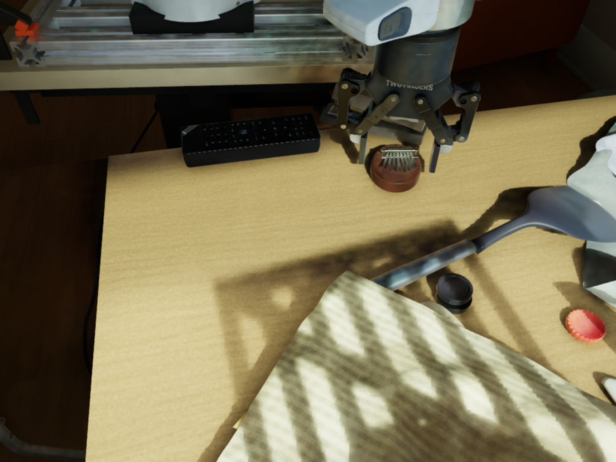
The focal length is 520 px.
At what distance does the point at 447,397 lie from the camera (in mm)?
367

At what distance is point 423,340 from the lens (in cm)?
41.0

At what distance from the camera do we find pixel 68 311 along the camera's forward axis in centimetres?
135.9

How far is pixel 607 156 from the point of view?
1.969 ft

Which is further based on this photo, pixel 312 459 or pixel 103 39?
pixel 103 39

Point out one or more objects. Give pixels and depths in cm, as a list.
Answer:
- utensil [596, 227]: 51.9 cm
- red disc [590, 326]: 45.3 cm
- short black cylinder [461, 293]: 46.7 cm

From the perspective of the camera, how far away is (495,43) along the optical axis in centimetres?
189.9

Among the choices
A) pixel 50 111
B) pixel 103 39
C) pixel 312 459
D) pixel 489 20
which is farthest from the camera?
pixel 50 111

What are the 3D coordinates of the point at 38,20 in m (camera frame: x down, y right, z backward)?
(-0.312, -0.400, -0.771)

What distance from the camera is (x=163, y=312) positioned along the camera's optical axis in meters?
0.465

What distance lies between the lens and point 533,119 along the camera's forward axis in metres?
0.677

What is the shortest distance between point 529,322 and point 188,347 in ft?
0.980

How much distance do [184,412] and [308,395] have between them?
0.101 meters

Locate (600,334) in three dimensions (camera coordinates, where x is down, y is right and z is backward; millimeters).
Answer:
(89, 251, -446)

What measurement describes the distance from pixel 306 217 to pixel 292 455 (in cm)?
25.9

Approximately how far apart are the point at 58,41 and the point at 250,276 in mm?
470

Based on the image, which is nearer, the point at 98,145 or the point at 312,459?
the point at 312,459

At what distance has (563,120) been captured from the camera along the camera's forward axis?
0.676 metres
